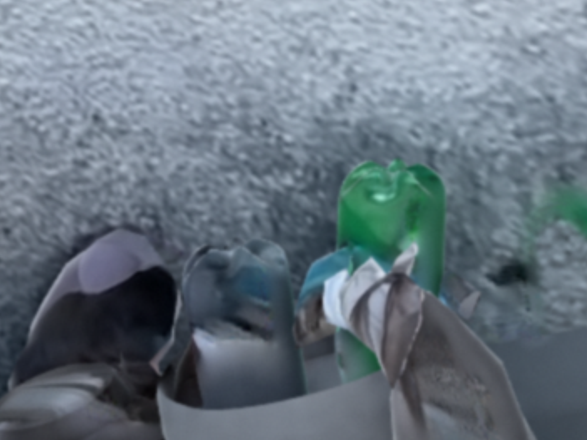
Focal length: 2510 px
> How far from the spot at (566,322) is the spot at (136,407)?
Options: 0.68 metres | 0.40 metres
0.40 metres
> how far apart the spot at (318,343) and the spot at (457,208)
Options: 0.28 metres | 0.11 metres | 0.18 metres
0.18 metres
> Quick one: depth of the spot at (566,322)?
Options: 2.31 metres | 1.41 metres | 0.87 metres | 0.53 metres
2.31 metres
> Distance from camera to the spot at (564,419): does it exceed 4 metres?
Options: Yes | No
No
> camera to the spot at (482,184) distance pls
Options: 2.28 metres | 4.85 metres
2.28 metres
